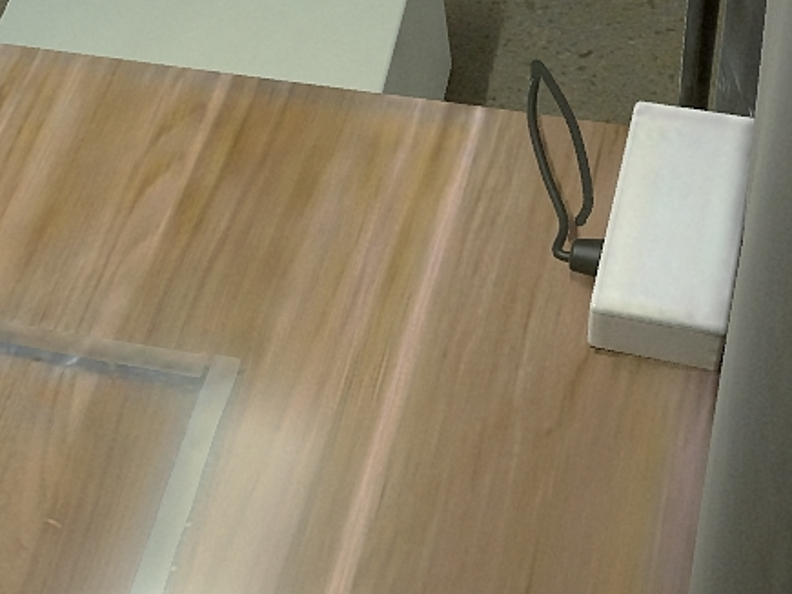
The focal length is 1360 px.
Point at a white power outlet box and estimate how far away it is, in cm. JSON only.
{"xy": [641, 308], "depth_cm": 69.9}
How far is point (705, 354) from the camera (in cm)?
70.8
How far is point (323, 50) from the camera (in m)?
1.63
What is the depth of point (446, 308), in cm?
77.1
